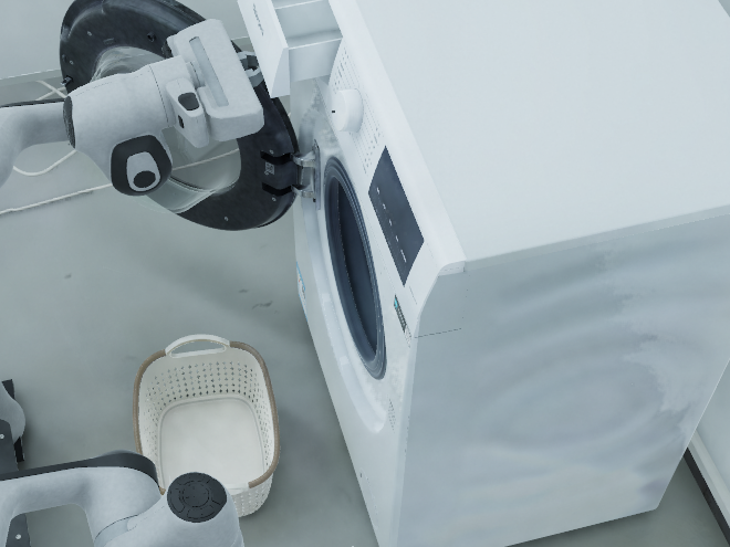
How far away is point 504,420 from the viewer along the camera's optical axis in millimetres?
1682

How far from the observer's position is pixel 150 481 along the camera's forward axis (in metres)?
1.504

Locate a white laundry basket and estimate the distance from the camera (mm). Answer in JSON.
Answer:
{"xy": [196, 430], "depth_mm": 2181}

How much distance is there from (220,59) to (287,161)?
281 mm

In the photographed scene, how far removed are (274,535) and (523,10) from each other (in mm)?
982

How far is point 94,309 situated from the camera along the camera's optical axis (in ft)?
7.714

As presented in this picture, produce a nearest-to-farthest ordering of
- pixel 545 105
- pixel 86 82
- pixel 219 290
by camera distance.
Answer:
pixel 545 105 < pixel 86 82 < pixel 219 290

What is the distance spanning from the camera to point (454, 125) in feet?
4.862

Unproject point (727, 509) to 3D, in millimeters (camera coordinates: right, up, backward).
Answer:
(598, -393, -2045)

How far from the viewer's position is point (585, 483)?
1927 millimetres

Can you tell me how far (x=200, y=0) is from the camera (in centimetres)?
258.9

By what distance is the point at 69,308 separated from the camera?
2.352m

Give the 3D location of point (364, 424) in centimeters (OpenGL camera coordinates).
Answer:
(-0.1, -23.5, -188.4)

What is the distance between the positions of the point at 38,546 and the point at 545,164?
3.749 feet

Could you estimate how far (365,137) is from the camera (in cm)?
153.5

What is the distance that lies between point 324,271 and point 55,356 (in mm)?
590

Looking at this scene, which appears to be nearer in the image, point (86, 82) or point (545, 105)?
point (545, 105)
